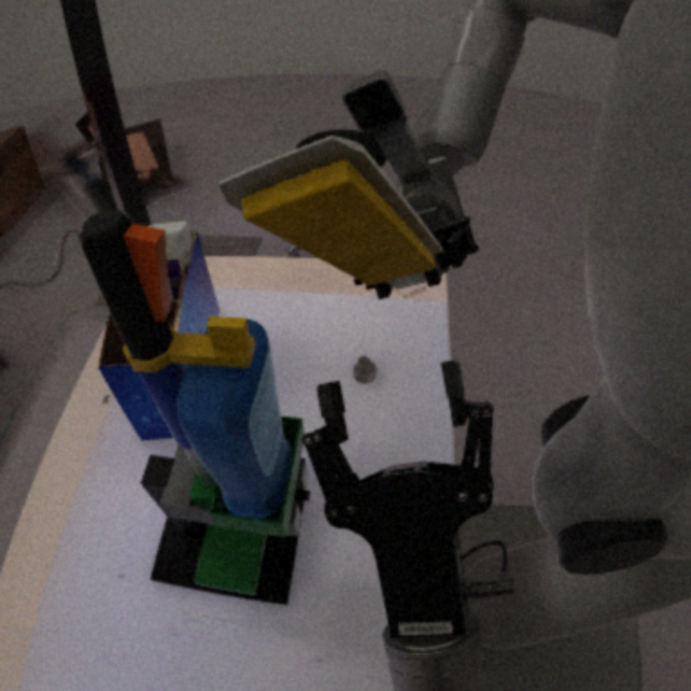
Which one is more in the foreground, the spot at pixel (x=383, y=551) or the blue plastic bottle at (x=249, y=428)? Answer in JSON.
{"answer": "spot at pixel (x=383, y=551)"}

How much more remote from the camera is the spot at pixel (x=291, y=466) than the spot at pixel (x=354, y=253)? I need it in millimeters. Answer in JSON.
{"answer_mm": 157}

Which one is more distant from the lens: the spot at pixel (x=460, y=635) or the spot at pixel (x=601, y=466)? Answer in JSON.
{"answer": "spot at pixel (x=601, y=466)"}

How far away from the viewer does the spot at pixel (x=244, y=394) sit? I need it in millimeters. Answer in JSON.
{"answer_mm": 277}

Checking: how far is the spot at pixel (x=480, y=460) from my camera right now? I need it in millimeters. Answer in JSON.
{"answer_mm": 234}

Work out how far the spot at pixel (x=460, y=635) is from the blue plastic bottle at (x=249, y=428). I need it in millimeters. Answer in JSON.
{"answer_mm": 171}

